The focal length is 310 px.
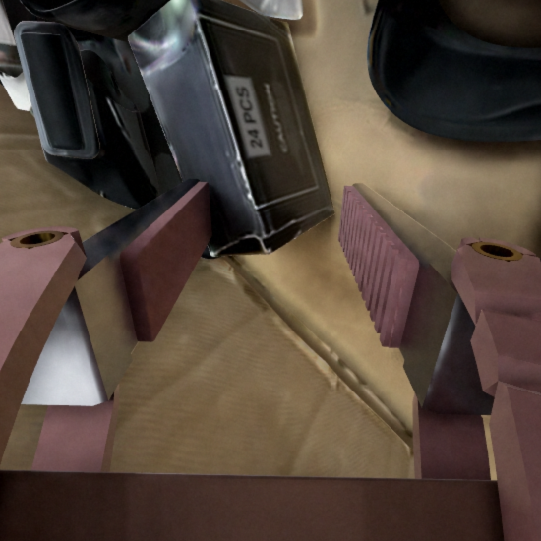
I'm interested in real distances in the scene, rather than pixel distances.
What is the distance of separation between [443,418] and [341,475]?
79mm

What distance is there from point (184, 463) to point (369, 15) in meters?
0.146

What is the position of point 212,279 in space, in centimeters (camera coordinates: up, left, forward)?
(-0.4, 2.7, 15.1)

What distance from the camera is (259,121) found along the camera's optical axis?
0.320 ft

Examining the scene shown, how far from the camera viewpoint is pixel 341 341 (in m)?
0.158

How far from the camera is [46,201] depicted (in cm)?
13.2

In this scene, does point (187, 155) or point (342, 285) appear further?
point (342, 285)

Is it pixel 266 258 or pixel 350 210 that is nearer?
pixel 350 210

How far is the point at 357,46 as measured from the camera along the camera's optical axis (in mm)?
102

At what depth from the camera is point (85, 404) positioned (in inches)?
2.05

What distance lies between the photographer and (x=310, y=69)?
11.4 cm

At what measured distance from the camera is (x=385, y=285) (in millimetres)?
61

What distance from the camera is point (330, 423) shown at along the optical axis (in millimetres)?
126

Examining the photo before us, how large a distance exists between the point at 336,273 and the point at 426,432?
9.8 cm

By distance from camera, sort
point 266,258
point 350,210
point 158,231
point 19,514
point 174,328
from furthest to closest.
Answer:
point 266,258, point 174,328, point 350,210, point 158,231, point 19,514

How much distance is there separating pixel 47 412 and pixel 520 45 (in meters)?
0.136

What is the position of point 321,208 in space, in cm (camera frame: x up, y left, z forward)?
(2.5, -2.0, 12.2)
